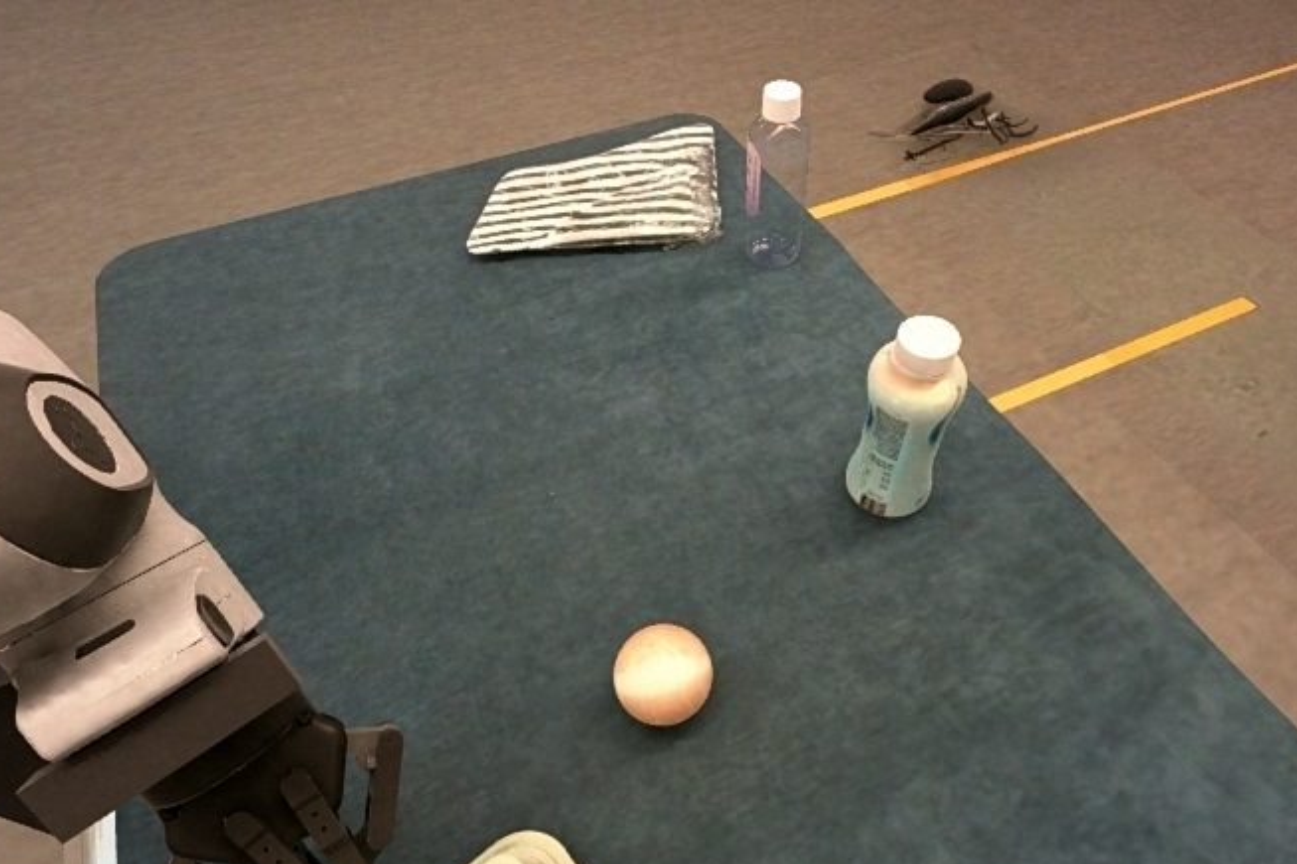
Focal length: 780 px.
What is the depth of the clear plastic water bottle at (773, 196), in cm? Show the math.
Real size ≈ 14.4 cm
Endpoints: (767, 265), (780, 123)
Size in the image = √((780 - 767)² + (265 - 123)²) = 143 px
Depth = focal length × real size / size in the image = 780 × 14.4 / 143 = 78.5 cm
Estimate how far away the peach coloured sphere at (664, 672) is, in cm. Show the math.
Real size ≈ 6.1 cm
Endpoints: (627, 709), (698, 639)
Size in the image = √((698 - 627)² + (709 - 639)²) = 100 px
Depth = focal length × real size / size in the image = 780 × 6.1 / 100 = 47.6 cm
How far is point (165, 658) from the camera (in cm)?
29.5
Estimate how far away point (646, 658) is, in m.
0.484
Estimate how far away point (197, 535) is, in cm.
36.6
